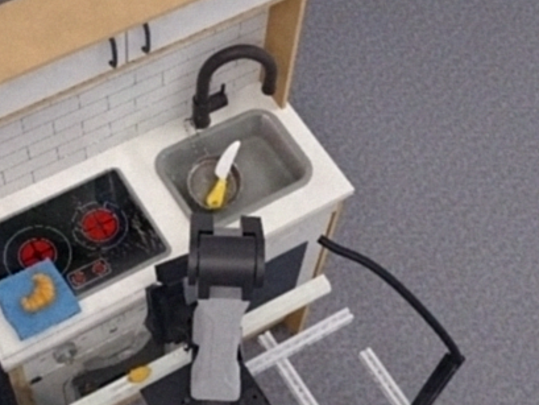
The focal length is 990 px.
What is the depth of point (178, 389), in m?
1.50
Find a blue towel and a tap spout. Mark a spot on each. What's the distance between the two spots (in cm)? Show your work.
Blue towel: pixel (33, 321), depth ≈ 153.7 cm
Tap spout: pixel (204, 95), depth ≈ 166.3 cm
Gap in the image plane ≈ 45.7 cm
Depth gap = 166.3 - 153.7 = 12.6 cm
Total distance = sqrt(gap in the image plane^2 + depth gap^2) = sqrt(45.7^2 + 12.6^2) = 47.4 cm
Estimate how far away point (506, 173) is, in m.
2.48
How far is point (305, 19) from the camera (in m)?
2.70
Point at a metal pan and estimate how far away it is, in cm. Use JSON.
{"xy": [202, 180], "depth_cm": 173.8}
